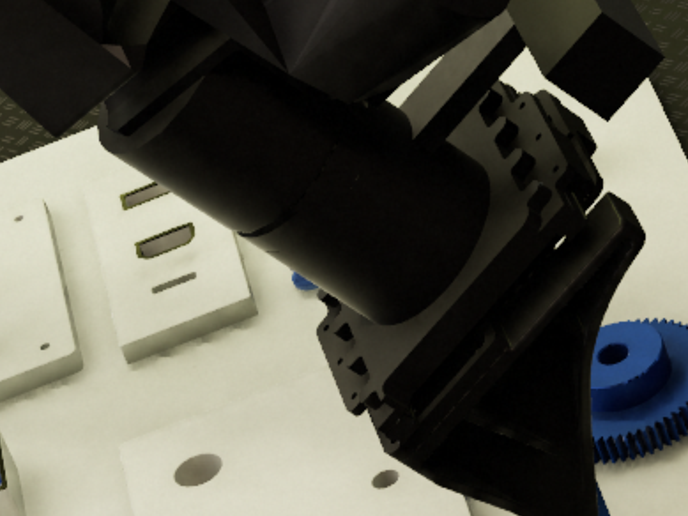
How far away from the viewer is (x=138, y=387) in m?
1.481

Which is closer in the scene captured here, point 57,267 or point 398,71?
point 398,71

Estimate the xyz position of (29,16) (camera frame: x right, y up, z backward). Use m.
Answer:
(-0.087, 0.067, -1.164)

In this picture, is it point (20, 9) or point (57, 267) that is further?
point (57, 267)

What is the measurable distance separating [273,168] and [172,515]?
22.3 cm

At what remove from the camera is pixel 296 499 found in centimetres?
137.5

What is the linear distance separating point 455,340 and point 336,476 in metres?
0.158

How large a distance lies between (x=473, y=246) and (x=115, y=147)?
0.360 feet

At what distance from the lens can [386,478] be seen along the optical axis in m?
1.373

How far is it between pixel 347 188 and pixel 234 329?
287mm

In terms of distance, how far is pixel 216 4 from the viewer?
1.166 m

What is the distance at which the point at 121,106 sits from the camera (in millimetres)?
1206

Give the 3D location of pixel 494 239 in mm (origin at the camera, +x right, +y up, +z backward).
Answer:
(44, 5, -1225)

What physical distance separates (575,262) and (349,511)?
0.544 feet

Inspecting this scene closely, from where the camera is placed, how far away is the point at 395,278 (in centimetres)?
122.7

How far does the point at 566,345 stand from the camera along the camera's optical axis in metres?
1.259

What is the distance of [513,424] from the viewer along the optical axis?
4.151 ft

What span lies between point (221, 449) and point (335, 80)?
26.7 cm

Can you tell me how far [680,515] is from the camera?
1.325 meters

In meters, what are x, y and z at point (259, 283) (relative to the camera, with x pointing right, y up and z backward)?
(-0.030, -0.009, -1.509)
